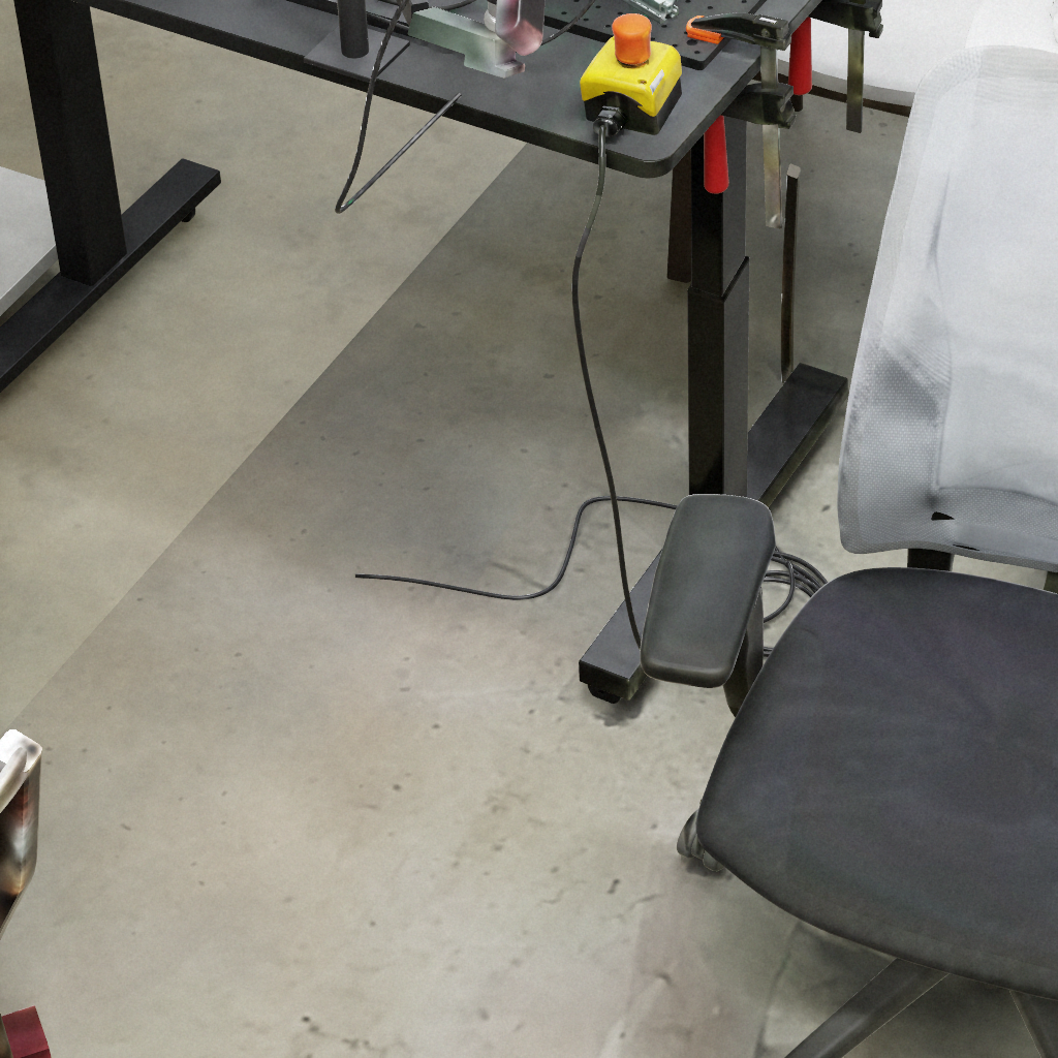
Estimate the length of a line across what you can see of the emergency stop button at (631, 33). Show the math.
True size ≈ 4.7 cm
Edge pixels: (631, 13), (631, 63)
Size in the image = 63 - 13 = 50 px
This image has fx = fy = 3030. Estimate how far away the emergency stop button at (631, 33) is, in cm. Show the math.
Depth = focal length × true size / size in the image = 3030 × 4.7 / 50 = 284.8 cm
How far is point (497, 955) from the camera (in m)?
3.227
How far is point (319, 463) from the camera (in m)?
3.812
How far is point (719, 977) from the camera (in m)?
3.197
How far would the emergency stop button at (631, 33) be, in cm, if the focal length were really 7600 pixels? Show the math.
Depth = focal length × true size / size in the image = 7600 × 4.7 / 50 = 714.4 cm
